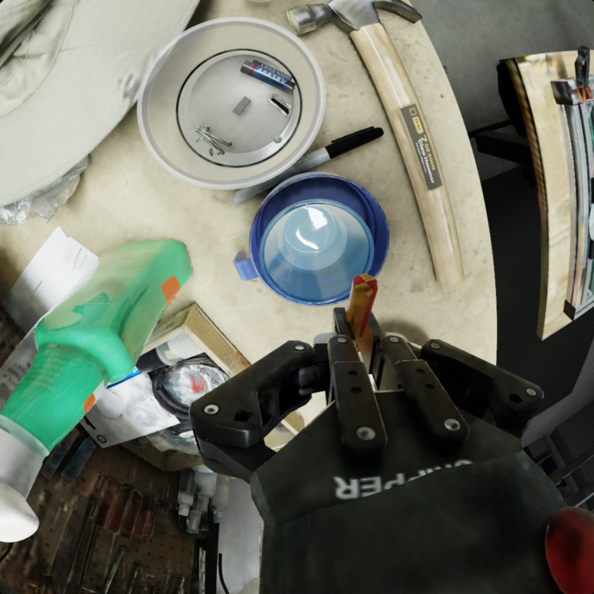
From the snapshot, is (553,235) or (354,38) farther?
(553,235)

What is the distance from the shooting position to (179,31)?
0.121 m

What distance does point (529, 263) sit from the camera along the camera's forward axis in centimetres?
133.5

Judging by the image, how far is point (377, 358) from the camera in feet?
0.417

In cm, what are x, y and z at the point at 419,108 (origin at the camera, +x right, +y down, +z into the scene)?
(9.6, -14.8, 17.9)

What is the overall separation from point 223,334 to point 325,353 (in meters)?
0.212

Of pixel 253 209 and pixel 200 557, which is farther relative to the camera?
pixel 200 557

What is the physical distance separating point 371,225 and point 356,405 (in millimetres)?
193

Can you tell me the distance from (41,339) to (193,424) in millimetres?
146

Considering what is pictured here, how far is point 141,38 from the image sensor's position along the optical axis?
117 millimetres

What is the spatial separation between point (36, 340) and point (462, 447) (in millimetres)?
237

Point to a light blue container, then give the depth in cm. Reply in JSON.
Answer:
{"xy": [333, 253], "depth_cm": 24.4}

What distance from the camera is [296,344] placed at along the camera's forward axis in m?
0.118

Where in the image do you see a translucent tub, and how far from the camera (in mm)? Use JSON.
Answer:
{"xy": [174, 74], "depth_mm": 150}

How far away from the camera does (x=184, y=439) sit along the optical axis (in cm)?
35.5

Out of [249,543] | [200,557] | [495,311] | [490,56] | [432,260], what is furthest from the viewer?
[490,56]

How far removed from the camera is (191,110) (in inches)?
7.31

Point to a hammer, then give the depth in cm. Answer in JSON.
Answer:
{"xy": [354, 17], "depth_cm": 13.8}

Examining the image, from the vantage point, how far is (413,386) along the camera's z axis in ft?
0.278

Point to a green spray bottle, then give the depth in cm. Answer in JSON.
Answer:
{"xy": [52, 397], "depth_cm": 10.4}

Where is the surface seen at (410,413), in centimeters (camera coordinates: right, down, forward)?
(3.6, 3.7, 8.2)
